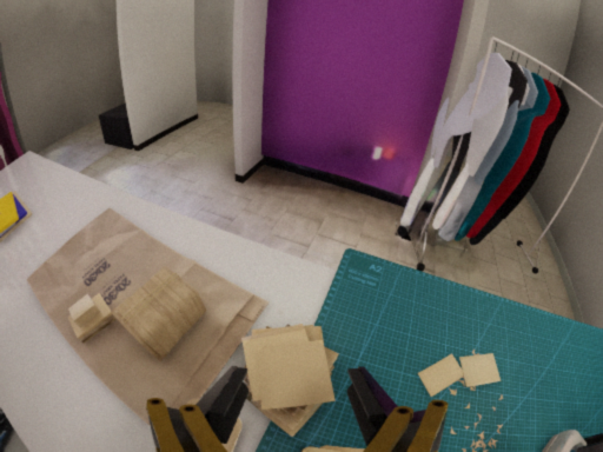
Input: From the wrist cam's point of view, where is the small tan card @ (445, 373) relative to the gripper's aim, horizontally and vertically?
Output: Right 16 cm / down 4 cm
Input: From the wrist cam's point of view, where is the spot at (340, 378) relative to the gripper's aim, horizontally and vertically?
Output: Right 4 cm / down 3 cm
Input: From the wrist cam's point of view, where is the spot at (170, 286) relative to the gripper's aim, horizontally and vertically?
Output: Left 13 cm / up 6 cm
